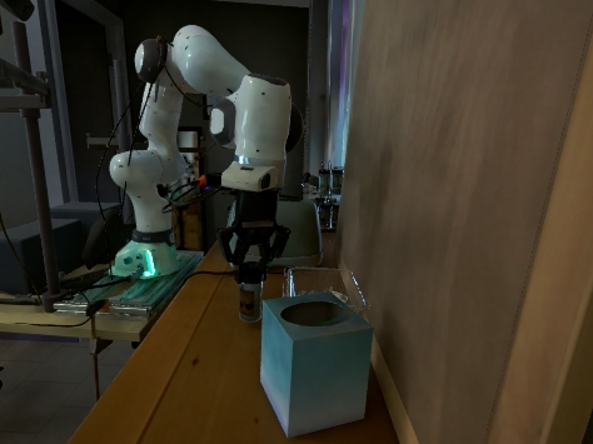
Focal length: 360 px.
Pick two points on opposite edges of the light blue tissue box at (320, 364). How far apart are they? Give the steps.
Real size ≈ 15.0 cm
Edges: (261, 363), (370, 366)
Size in the image = √((370 − 261)² + (366 − 363)²) = 109 px
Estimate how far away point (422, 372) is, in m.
0.382
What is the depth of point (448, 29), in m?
0.396
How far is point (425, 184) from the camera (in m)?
0.420
